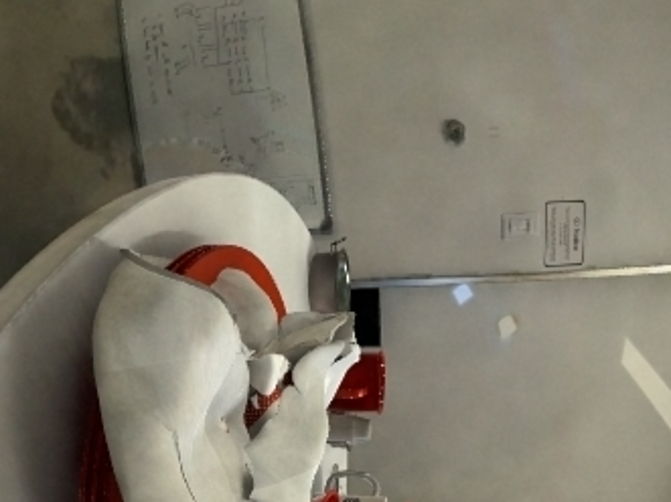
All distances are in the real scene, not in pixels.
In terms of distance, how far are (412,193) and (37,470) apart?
4.215ft

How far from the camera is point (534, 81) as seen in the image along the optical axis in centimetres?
120.1

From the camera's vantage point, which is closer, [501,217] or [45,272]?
[45,272]

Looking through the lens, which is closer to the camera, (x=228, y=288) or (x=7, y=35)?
(x=228, y=288)

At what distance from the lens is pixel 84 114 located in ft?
3.74

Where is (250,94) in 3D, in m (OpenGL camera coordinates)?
(-0.241, 0.468, -1.313)

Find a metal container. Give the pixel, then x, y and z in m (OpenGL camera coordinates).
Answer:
(325,280), at (-0.012, -0.034, -0.547)

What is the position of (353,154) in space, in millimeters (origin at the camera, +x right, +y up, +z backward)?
(57, 279, -1345)

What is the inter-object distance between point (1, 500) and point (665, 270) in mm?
1648

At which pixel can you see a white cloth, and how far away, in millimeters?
[165,357], 130 millimeters

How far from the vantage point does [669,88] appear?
112.1cm

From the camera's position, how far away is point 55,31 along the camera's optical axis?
100.3 centimetres

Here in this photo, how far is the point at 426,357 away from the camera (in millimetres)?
1475

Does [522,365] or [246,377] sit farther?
[522,365]

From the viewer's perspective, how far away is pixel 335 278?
0.55 metres

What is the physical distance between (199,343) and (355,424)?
0.47m

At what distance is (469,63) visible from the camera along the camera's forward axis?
1.22m

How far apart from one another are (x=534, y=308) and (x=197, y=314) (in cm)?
140.9

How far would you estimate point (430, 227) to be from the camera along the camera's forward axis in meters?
1.37
